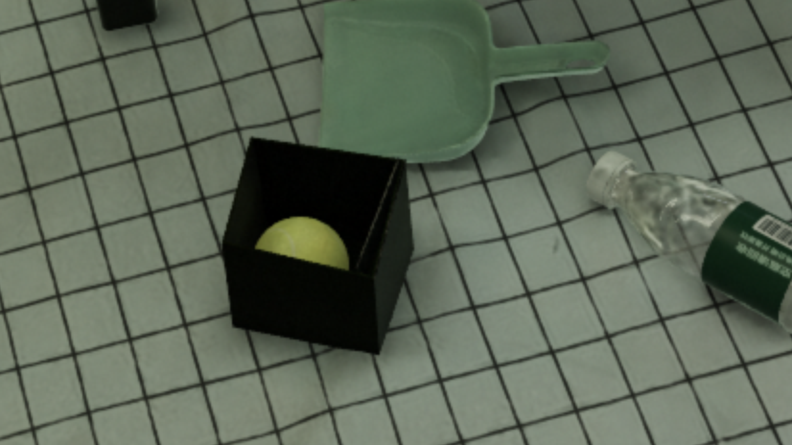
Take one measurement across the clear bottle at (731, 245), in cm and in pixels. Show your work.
True span ≈ 6.0 cm
Opposite edges: (709, 285), (755, 204)
Span in the image = √((755 − 709)² + (285 − 204)²) = 93 px
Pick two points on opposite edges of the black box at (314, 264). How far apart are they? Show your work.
True span ≈ 12.9 cm
Opposite edges: (302, 341), (333, 150)
Span in the image = √((333 − 302)² + (341 − 150)²) = 193 px
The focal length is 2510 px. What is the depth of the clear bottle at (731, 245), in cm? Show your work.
Distance = focal length × true span ÷ span in the image = 2510 × 6.0 ÷ 93 = 161.9 cm
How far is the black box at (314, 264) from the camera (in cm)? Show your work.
Distance = focal length × true span ÷ span in the image = 2510 × 12.9 ÷ 193 = 167.8 cm
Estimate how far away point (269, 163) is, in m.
1.64
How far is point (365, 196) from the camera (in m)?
1.64
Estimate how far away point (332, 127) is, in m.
1.74
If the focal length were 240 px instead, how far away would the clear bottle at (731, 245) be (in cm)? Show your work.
Distance = focal length × true span ÷ span in the image = 240 × 6.0 ÷ 93 = 15.5 cm
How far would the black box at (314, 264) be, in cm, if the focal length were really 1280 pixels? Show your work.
Distance = focal length × true span ÷ span in the image = 1280 × 12.9 ÷ 193 = 85.6 cm
